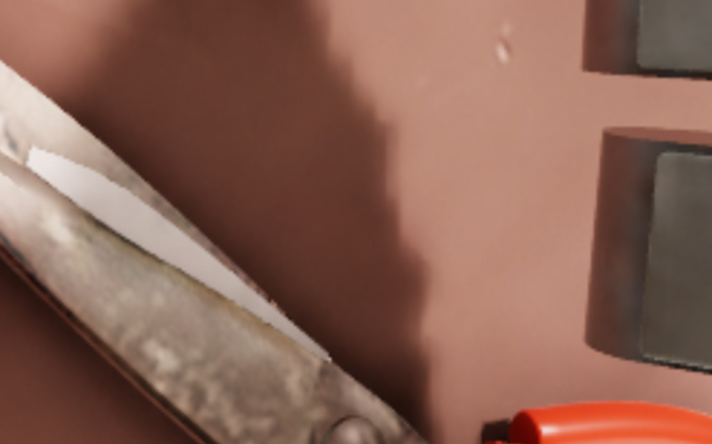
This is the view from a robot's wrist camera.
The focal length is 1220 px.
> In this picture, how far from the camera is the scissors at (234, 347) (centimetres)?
16.6
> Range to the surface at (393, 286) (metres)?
0.194
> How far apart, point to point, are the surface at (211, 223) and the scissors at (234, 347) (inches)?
0.8
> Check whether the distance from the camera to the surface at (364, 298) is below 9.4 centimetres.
no
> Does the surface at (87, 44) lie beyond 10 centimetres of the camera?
yes
